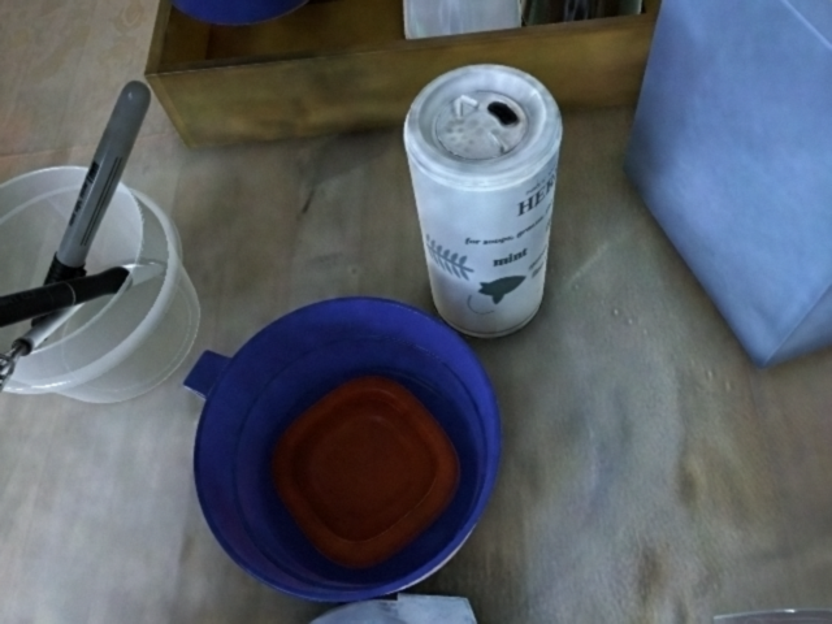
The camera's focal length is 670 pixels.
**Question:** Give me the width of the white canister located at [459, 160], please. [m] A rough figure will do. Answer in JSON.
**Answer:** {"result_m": 0.05}

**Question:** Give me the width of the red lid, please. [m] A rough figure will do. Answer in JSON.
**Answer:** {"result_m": 0.07}

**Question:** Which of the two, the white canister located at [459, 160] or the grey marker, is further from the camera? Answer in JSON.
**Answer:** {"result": "grey marker"}

